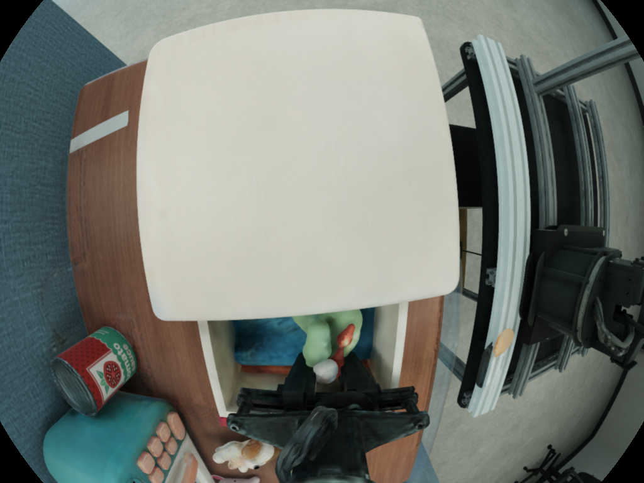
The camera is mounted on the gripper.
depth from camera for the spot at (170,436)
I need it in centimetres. 17.0 cm
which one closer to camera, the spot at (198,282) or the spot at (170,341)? The spot at (198,282)
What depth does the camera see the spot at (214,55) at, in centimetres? 8.9 cm
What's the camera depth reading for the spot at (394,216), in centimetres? 10.4 cm
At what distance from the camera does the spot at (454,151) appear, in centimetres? 40.7 cm
